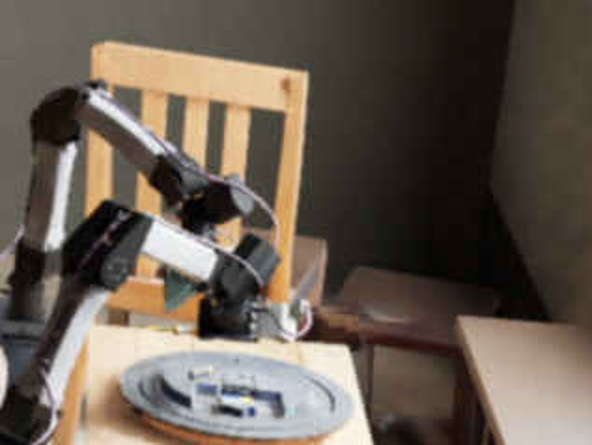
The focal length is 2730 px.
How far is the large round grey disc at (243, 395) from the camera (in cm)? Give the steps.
Actual size ≈ 38.3 cm
Edge pixels: (121, 382), (350, 407)
Size in the image = sqrt((350 - 121)^2 + (407 - 382)^2) = 230 px
Depth = focal length * actual size / size in the image = 2730 * 38.3 / 230 = 454.6 cm
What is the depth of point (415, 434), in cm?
573.4
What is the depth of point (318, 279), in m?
5.512
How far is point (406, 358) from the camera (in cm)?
616.2
